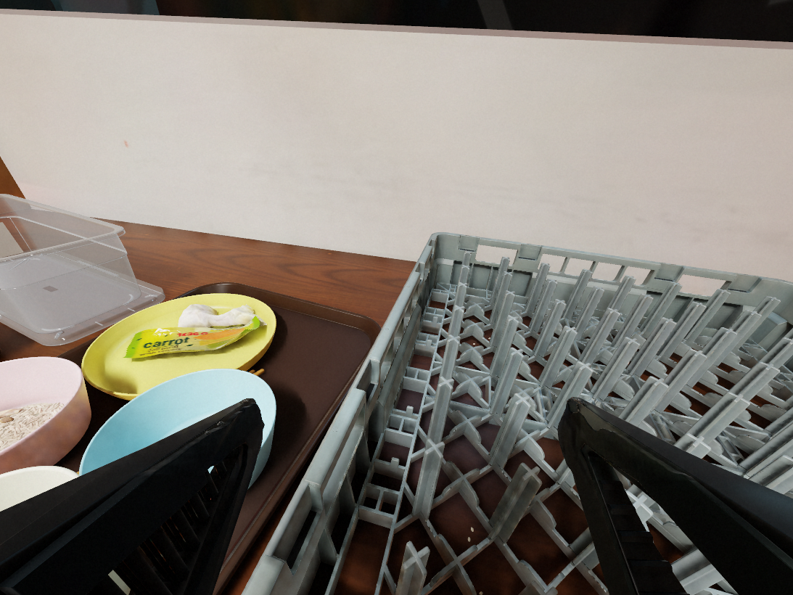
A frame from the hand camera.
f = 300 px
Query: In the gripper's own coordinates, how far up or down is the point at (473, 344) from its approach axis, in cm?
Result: Down by 13.9 cm.
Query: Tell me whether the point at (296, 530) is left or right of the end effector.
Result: Left.
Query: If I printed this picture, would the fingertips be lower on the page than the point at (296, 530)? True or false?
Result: False.
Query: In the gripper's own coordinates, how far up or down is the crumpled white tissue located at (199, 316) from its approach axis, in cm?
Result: Down by 9.1 cm.
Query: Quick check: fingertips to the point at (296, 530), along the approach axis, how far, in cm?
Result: 0.9 cm.
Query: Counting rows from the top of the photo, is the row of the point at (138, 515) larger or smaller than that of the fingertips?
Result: Larger.
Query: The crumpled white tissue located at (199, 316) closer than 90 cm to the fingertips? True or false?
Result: True.
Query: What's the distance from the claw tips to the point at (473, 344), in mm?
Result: 324 mm.
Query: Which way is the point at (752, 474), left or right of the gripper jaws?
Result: Right.
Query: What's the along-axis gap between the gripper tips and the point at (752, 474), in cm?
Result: 10.1 cm.
